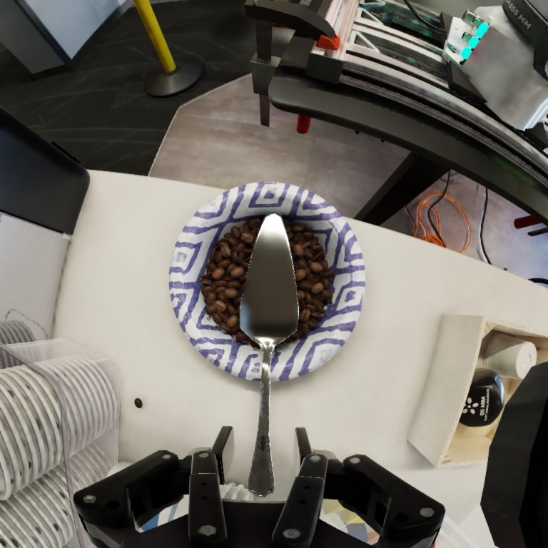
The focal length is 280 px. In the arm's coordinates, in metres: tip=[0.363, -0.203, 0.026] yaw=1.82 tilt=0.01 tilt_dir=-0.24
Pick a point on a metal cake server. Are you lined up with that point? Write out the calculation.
Metal cake server: pixel (262, 321)
Spot straight below the gripper: (263, 423)
Gap right in the picture: about -0.003 m
Gap up in the picture: about 0.074 m
Picture right, in the arm's axes = (cos(yaw), sin(yaw)) = (cos(1.82), sin(1.82)) = (-0.247, 0.969)
Picture up, in the arm's axes = (-sin(yaw), cos(yaw)) = (-0.969, -0.247)
Move = gap right * picture right + gap up * picture up = -0.003 * (-0.247, 0.969) + 0.074 * (-0.969, -0.247) = (-0.071, -0.021) m
New position = tip + move = (0.363, -0.203) + (-0.071, -0.021) = (0.292, -0.224) m
Distance to move = sqrt((-0.071)^2 + (-0.021)^2) = 0.074 m
Lined up (within 0.02 m)? 0.074 >= 0.02, so no
